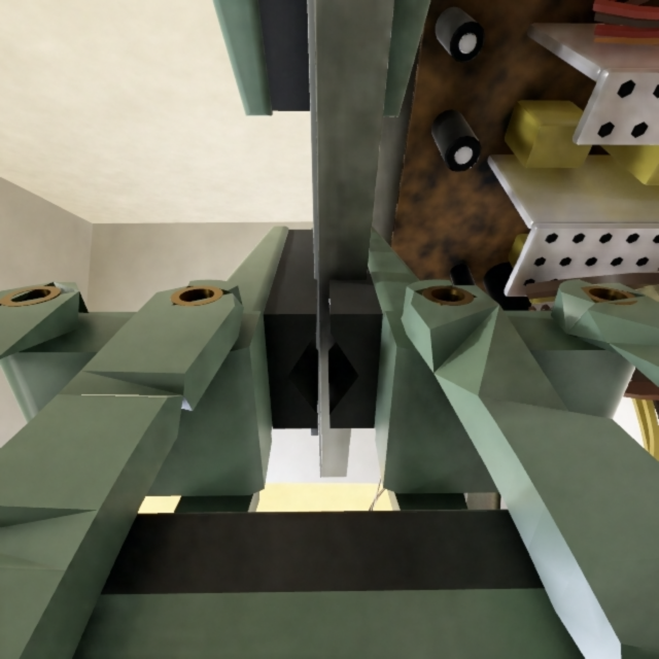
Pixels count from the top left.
**Find the depth of the spot at pixel <390, 128>.
(1) 0.71m
(2) 0.23m
(3) 0.40m
(4) 0.13m**
4

**Which is closer to the camera if you compare the spot at pixel <342, 283> and the spot at pixel <353, 590>?
(1) the spot at pixel <342, 283>
(2) the spot at pixel <353, 590>**
2

**If I'm looking through this camera, how far away is the spot at pixel <592, 280>?
(1) 0.15m
(2) 0.10m**
2

**what depth is the spot at pixel <604, 80> at
(1) 0.05m
(2) 0.19m
(3) 0.08m
(4) 0.12m**
3

**how far the spot at pixel <604, 80> from the spot at pixel <353, 590>
(1) 0.10m
(2) 0.05m**
1

**Looking at this photo, what's the depth of the spot at pixel <273, 423>?
(1) 0.03m
(2) 0.04m
(3) 0.02m
(4) 0.07m**
4

